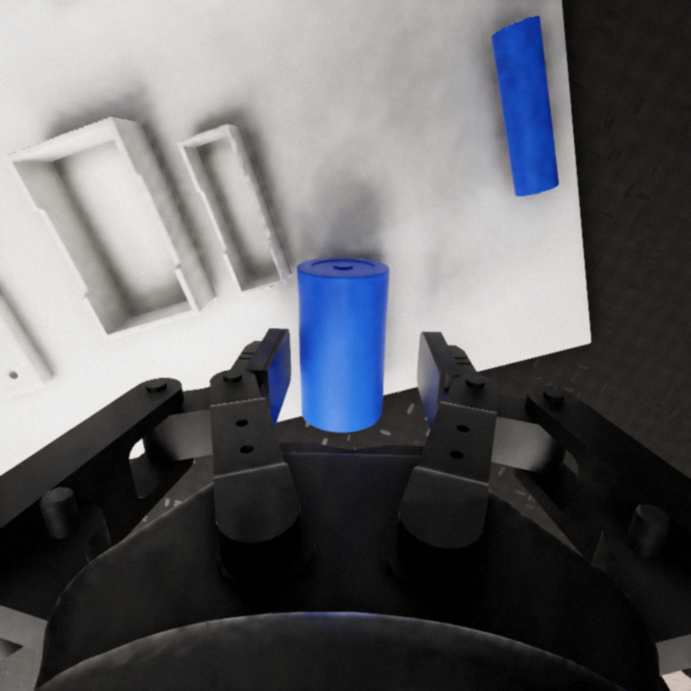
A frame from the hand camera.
[request] Measure the straight-line distance from the large blue cylinder near (357, 293) to the narrow blue cylinder near (517, 67). (in cm)
[reply] ~8.3 centimetres
[request] How far does the camera sit from the large blue cylinder near (357, 293)? (in cm)
[reply] ~13.8 centimetres
[request] Given the narrow blue cylinder near (517, 67) and pixel (549, 294), return the one closer to the camera.
[reply] the narrow blue cylinder near (517, 67)
[request] Checking: how far is pixel (32, 333) from my camera right now? (in cm)
[reply] ~18.1 centimetres
[request] I need to know which is nearer the camera, pixel (439, 593) or pixel (645, 89).
[reply] pixel (439, 593)
[request] Tell me the distance between the camera and pixel (498, 462). (in cm)
[reply] ~11.3 centimetres
[request] hey which is further back, pixel (428, 277) or pixel (662, 437)
[reply] pixel (662, 437)
